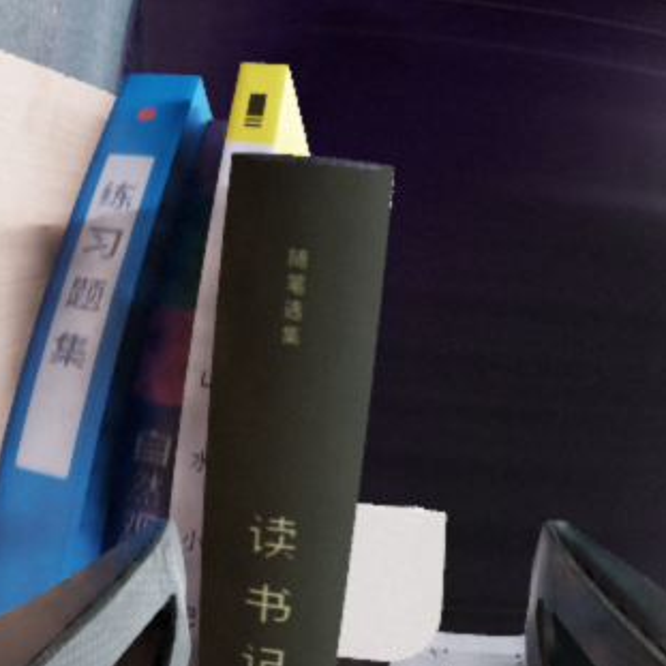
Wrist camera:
Along the viewing direction, how far away is the blue book seen at x=138, y=228? A rough figure will do. Answer: Estimated at 17 cm.
Could you figure out which of the black hardcover book seen at x=288, y=596 and the spot at pixel x=168, y=219 is farther away? Answer: The farther one is the spot at pixel x=168, y=219.
Depth reading at the spot at pixel x=624, y=549? A rough figure will do. Answer: 157 cm, roughly.
Compute the depth of the spot at pixel x=153, y=322 in camera coordinates. A rough figure will do. Answer: Close to 18 cm.
Kindly provide the distance between the black hardcover book seen at x=288, y=596 and the blue book seen at x=138, y=228. A rough figure will do. Answer: My estimate is 11 cm.
What distance is the spot at pixel x=403, y=153 from the camera at? A rough figure will do. Answer: The camera is 149 cm from the spot at pixel x=403, y=153.
Estimate how far from the lens the spot at pixel x=382, y=112 is. A rough figure will do. Answer: 146 cm from the camera.
What's the depth to the spot at pixel x=148, y=249? A rough figure will do. Answer: 18 cm.
